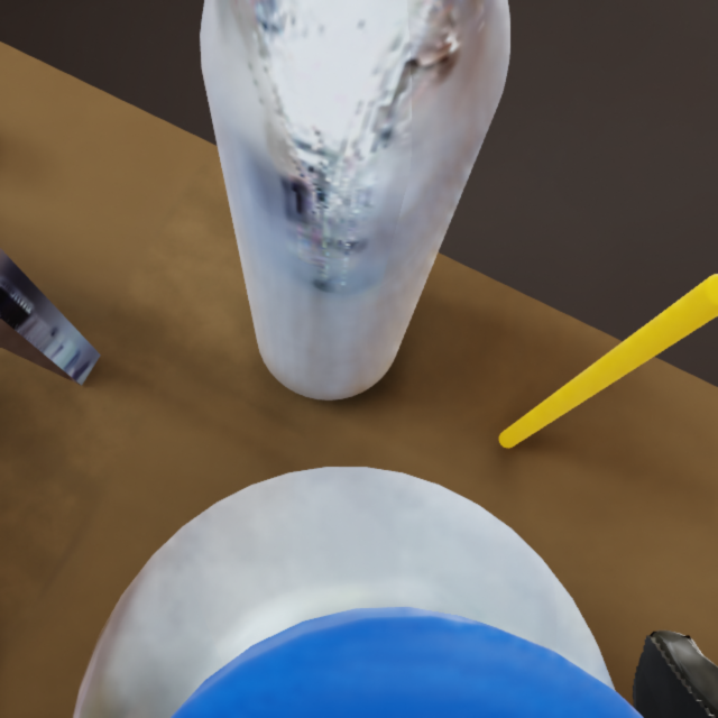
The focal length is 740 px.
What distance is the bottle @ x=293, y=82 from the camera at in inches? 3.9
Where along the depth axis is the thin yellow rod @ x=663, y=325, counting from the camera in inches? 5.3
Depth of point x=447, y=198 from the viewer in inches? 5.1
